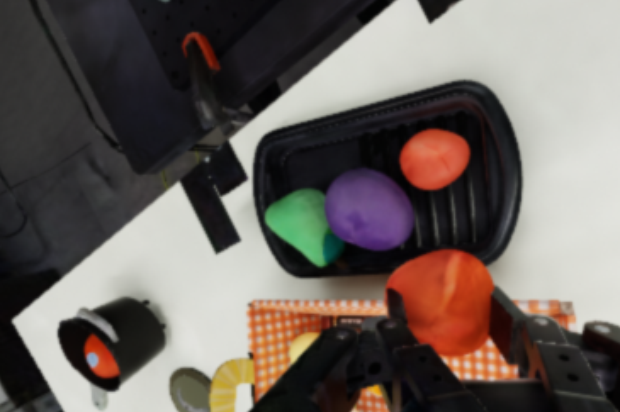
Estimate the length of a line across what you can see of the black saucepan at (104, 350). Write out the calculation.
Real size ≈ 13.5 cm
Opposite edges: (76, 369), (156, 316)
Size in the image = √((156 − 76)² + (369 − 316)²) = 96 px
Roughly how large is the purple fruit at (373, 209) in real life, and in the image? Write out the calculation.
Real size ≈ 8.1 cm
Opposite edges: (326, 192), (414, 225)
Size in the image = √((414 − 326)² + (225 − 192)²) = 94 px
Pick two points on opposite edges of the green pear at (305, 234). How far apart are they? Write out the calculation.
Real size ≈ 7.4 cm
Opposite edges: (288, 193), (319, 265)
Size in the image = √((319 − 288)² + (265 − 193)²) = 78 px
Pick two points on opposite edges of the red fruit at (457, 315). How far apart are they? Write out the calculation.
Real size ≈ 5.1 cm
Opposite edges: (423, 254), (477, 350)
Size in the image = √((477 − 423)² + (350 − 254)²) = 110 px
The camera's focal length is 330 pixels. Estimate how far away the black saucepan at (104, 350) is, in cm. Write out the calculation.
Distance from the camera = focal length × real size / size in the image = 330 × 13.5 / 96 = 46.4 cm
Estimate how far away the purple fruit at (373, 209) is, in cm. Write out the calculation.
Distance from the camera = focal length × real size / size in the image = 330 × 8.1 / 94 = 28.4 cm
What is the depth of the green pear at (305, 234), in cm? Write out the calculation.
Distance from the camera = focal length × real size / size in the image = 330 × 7.4 / 78 = 31.3 cm
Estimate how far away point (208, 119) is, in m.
0.316
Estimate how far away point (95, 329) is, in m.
0.417
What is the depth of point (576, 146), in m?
0.259
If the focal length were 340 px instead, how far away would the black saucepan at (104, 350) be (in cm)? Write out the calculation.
Distance from the camera = focal length × real size / size in the image = 340 × 13.5 / 96 = 47.8 cm
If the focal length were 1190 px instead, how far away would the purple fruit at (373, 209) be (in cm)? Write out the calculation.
Distance from the camera = focal length × real size / size in the image = 1190 × 8.1 / 94 = 102.5 cm
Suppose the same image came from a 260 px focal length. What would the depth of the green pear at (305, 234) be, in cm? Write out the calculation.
Distance from the camera = focal length × real size / size in the image = 260 × 7.4 / 78 = 24.7 cm
